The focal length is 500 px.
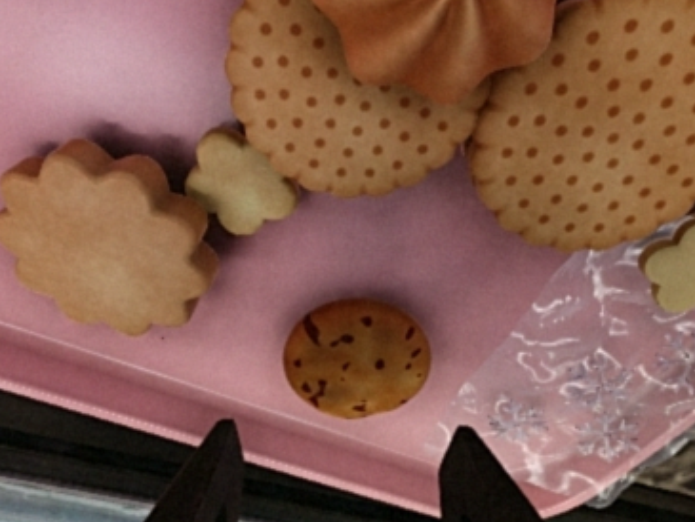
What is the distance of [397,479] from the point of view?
0.146 metres

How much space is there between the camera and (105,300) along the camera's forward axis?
102 mm

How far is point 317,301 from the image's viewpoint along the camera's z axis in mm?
116

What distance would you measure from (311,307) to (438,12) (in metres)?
0.073

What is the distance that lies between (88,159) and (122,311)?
0.110 ft

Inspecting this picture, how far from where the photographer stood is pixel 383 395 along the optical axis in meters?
0.120

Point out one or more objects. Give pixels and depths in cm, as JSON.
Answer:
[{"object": "brown round cookie", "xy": [324, 353], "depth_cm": 11.2}, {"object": "small pale yellow cookie", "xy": [256, 185], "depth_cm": 9.4}, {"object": "flower cookie", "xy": [61, 239], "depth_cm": 9.4}]

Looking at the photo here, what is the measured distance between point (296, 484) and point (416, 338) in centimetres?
8.0

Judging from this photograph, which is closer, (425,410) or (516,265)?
(516,265)

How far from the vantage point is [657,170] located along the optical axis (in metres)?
0.087

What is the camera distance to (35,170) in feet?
0.288

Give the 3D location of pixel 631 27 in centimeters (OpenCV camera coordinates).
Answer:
(4.1, -3.4, 7.4)

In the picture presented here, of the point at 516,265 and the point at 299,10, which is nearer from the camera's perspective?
the point at 299,10

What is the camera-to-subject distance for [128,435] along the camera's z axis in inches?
5.79

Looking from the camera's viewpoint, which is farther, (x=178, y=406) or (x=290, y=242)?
(x=178, y=406)

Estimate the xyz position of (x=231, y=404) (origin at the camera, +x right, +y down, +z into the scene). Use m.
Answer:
(-0.031, 0.038, 0.134)

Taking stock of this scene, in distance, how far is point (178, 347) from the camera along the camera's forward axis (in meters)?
0.123

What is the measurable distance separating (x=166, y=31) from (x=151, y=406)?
0.290 ft
